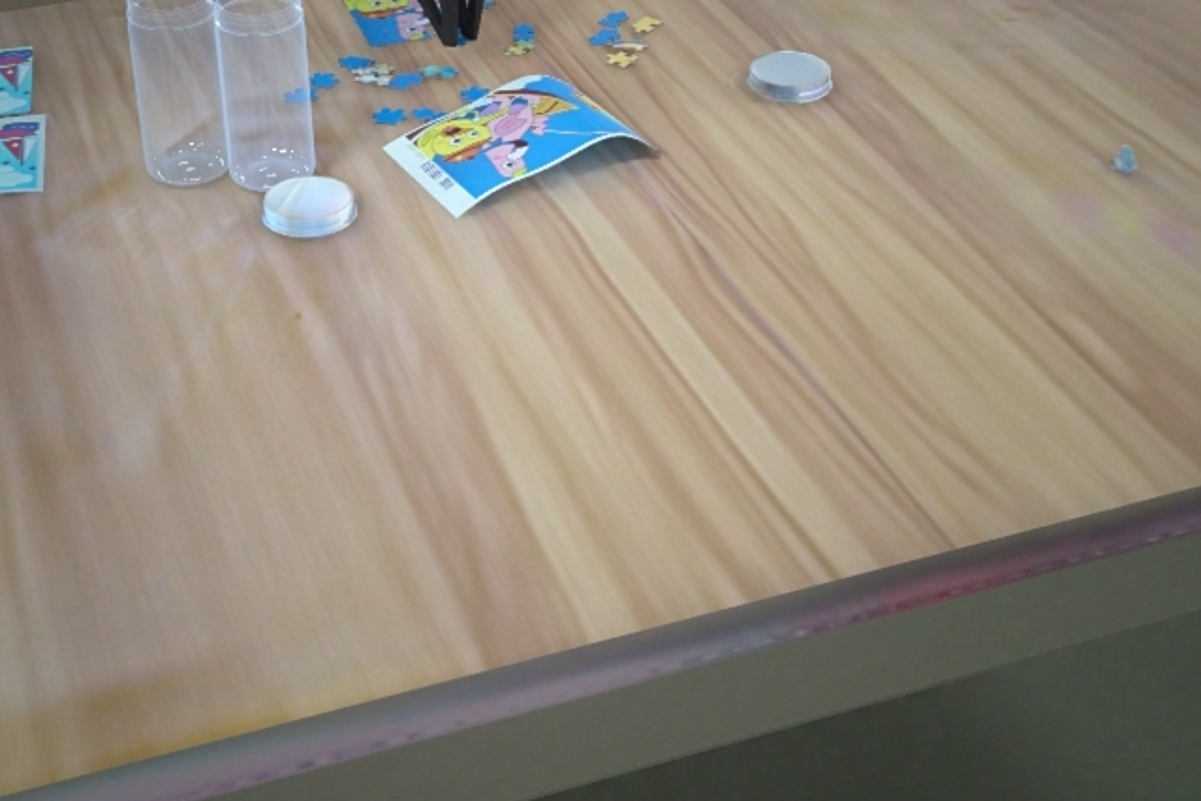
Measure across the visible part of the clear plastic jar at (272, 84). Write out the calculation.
True size ≈ 5.5 cm
Edge pixels: (220, 90), (309, 81)
Size in the image = √((309 - 220)² + (90 - 81)²) = 89 px
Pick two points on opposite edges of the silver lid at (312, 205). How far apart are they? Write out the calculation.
True size ≈ 5.6 cm
Edge pixels: (263, 205), (357, 205)
Size in the image = 357 - 263 = 94 px
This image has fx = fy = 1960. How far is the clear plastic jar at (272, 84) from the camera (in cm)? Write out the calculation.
Distance from the camera = focal length × true size / size in the image = 1960 × 5.5 / 89 = 121.1 cm
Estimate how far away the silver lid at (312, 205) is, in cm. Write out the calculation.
Distance from the camera = focal length × true size / size in the image = 1960 × 5.6 / 94 = 116.8 cm
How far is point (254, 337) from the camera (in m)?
1.092
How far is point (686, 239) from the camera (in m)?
1.172
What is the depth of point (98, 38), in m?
1.413
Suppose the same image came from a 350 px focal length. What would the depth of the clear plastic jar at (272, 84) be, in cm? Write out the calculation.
Distance from the camera = focal length × true size / size in the image = 350 × 5.5 / 89 = 21.6 cm
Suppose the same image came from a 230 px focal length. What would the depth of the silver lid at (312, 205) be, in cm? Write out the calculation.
Distance from the camera = focal length × true size / size in the image = 230 × 5.6 / 94 = 13.7 cm
